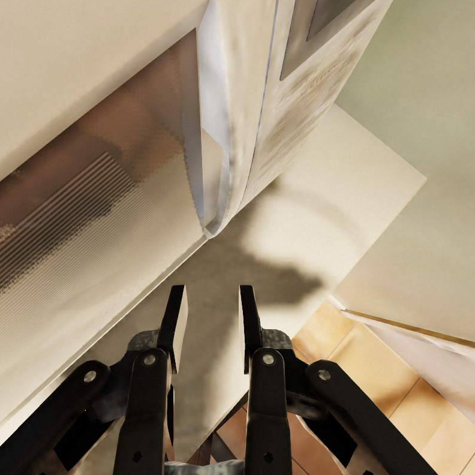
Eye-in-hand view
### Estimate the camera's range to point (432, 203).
approx. 36 centimetres

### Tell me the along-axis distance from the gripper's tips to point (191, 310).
approx. 12 centimetres

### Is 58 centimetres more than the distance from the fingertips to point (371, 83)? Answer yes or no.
yes

